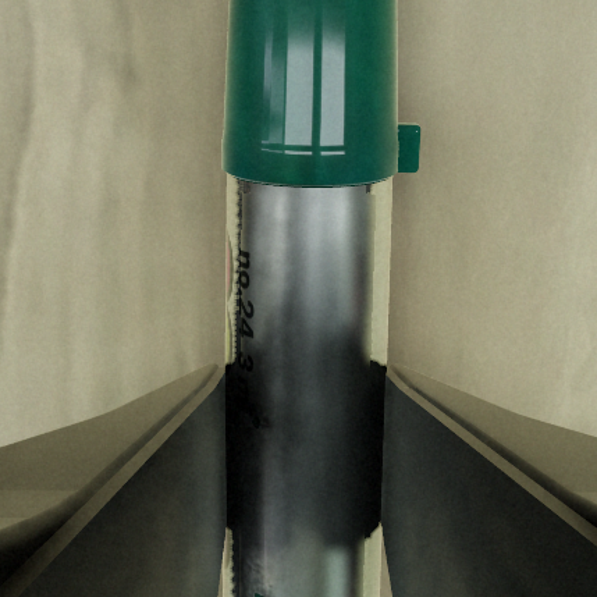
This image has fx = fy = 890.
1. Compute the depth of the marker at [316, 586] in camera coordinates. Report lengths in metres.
0.097
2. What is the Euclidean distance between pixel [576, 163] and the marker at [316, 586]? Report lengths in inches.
2.4
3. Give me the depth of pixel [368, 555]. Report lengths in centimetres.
10.0
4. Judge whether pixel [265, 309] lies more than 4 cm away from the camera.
Yes.
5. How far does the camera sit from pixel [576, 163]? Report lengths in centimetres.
11.3
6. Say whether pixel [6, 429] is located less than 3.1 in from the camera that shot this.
No.
